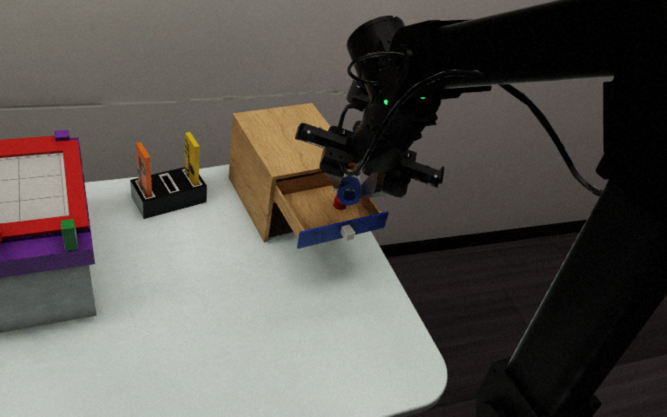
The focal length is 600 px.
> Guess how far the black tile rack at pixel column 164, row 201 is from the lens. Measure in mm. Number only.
823
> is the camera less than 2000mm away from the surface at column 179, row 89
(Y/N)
Y.
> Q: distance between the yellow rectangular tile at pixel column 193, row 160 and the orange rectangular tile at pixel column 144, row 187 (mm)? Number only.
74
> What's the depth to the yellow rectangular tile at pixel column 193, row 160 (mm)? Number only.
822
